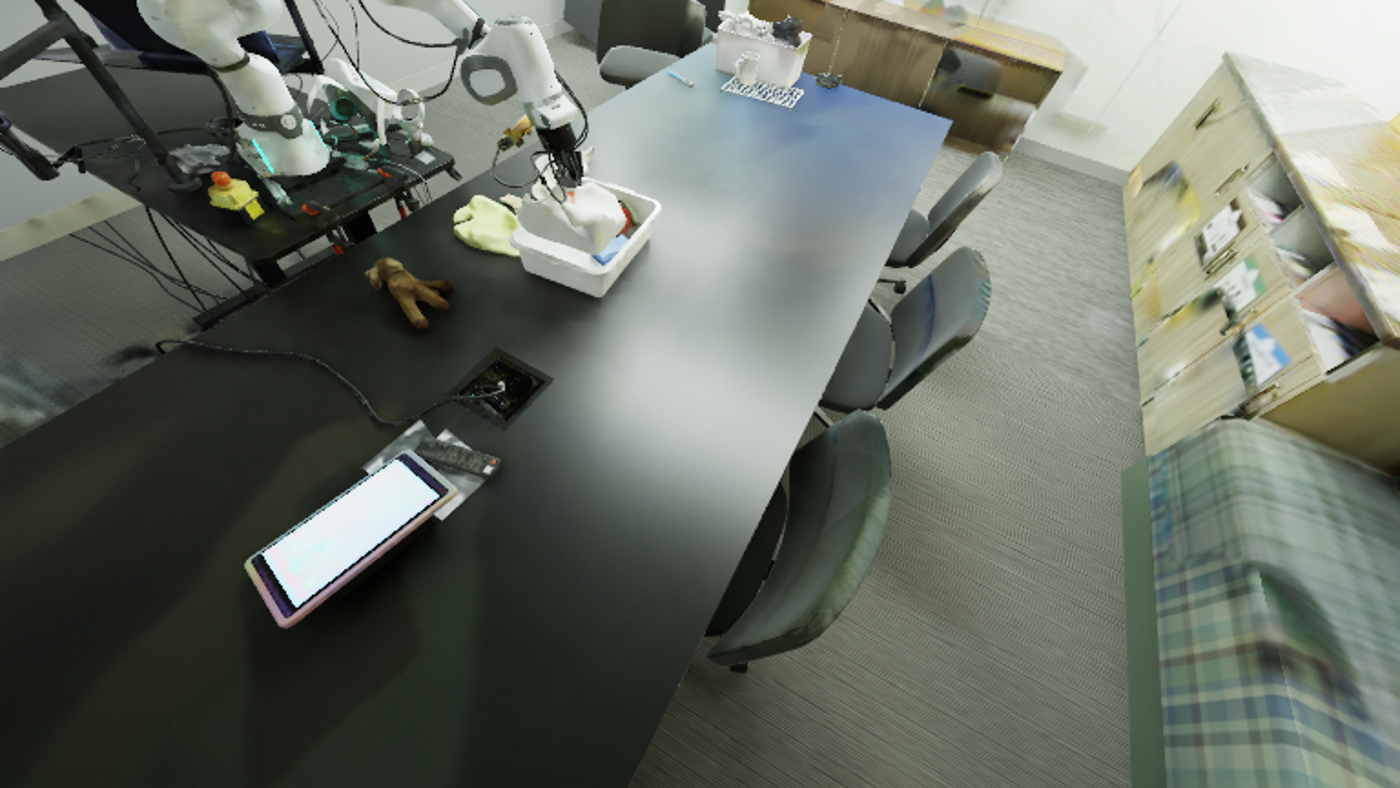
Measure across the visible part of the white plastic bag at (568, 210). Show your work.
True span ≈ 22.9 cm
Edges: (523, 195), (621, 228)
Apparent span = sqrt((621 - 523)^2 + (228 - 195)^2) = 103 px
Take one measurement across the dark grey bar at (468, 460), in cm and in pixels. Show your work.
True span ≈ 16.4 cm
Edges: (417, 445), (497, 470)
Apparent span = sqrt((497 - 417)^2 + (470 - 445)^2) = 84 px
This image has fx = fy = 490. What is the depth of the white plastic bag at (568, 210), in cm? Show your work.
Depth = focal length * true span / apparent span = 490 * 22.9 / 103 = 108.9 cm
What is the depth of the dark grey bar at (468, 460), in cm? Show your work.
Depth = focal length * true span / apparent span = 490 * 16.4 / 84 = 95.7 cm
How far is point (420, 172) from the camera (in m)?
1.401
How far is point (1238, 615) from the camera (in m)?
1.295
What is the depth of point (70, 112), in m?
1.390
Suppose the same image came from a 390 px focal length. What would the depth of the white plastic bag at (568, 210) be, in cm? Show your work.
Depth = focal length * true span / apparent span = 390 * 22.9 / 103 = 86.7 cm
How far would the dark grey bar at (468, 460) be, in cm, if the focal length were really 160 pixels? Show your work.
Depth = focal length * true span / apparent span = 160 * 16.4 / 84 = 31.2 cm
